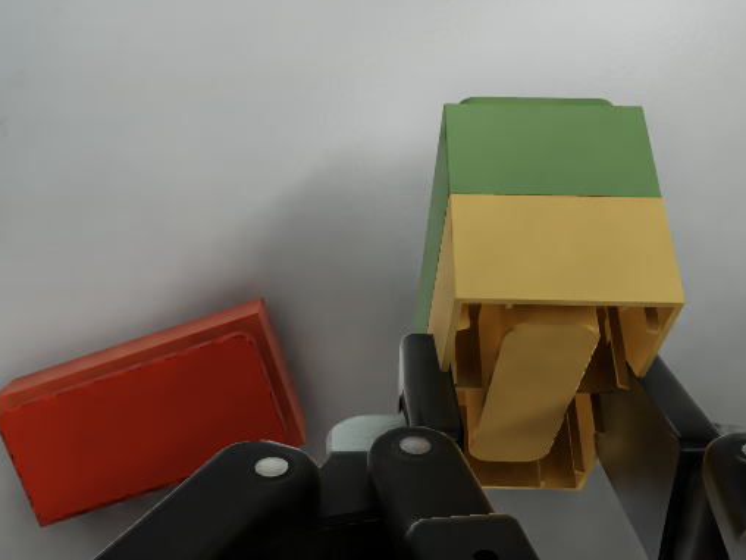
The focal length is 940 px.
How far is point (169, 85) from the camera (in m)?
0.210
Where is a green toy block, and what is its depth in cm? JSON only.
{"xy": [479, 128], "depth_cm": 14.7}
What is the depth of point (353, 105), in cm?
21.1
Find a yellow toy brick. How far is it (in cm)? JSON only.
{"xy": [551, 280], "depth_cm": 13.1}
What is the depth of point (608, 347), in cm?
16.2
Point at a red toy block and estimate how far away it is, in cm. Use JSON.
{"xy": [157, 388], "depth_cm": 20.1}
